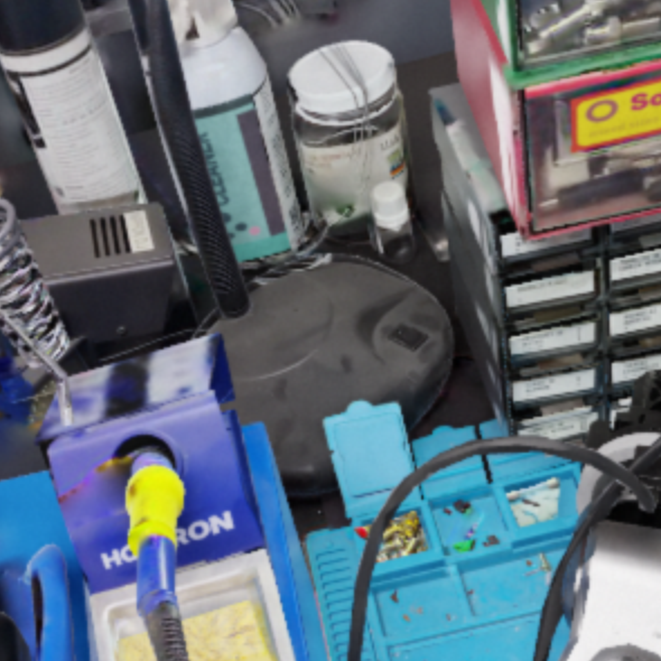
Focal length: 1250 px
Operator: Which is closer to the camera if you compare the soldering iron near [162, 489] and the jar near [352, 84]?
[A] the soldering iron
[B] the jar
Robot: A
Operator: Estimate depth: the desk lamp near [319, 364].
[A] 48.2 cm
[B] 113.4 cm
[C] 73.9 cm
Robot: C
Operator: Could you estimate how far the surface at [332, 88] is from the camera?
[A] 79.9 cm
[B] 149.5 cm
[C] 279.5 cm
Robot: A
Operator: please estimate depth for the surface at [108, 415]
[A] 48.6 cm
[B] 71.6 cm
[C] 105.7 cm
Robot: A
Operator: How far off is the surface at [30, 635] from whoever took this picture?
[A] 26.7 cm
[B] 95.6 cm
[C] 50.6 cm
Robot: C
